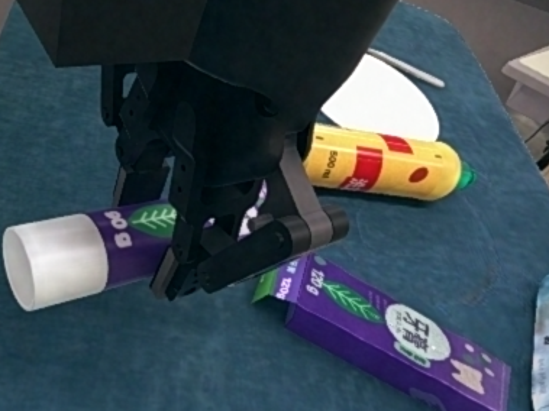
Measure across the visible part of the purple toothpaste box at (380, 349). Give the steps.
Actual span ≈ 6.3 cm
Opposite edges: (367, 373), (405, 306)
Apparent span = √((405 - 367)² + (373 - 306)²) = 77 px
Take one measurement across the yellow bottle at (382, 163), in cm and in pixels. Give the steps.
Actual span ≈ 5.9 cm
Opposite edges: (378, 193), (387, 134)
Apparent span = √((387 - 378)² + (193 - 134)²) = 60 px
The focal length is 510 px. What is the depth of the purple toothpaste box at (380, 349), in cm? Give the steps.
Distance = focal length × actual span / apparent span = 510 × 6.3 / 77 = 41.7 cm
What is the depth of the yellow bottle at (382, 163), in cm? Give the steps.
Distance = focal length × actual span / apparent span = 510 × 5.9 / 60 = 50.1 cm
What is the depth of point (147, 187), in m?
0.240
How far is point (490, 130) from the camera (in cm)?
73.1
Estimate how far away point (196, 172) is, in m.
0.170
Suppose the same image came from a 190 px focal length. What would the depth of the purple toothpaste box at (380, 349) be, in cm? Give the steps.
Distance = focal length × actual span / apparent span = 190 × 6.3 / 77 = 15.5 cm
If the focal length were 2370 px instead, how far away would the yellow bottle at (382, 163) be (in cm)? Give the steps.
Distance = focal length × actual span / apparent span = 2370 × 5.9 / 60 = 233.1 cm
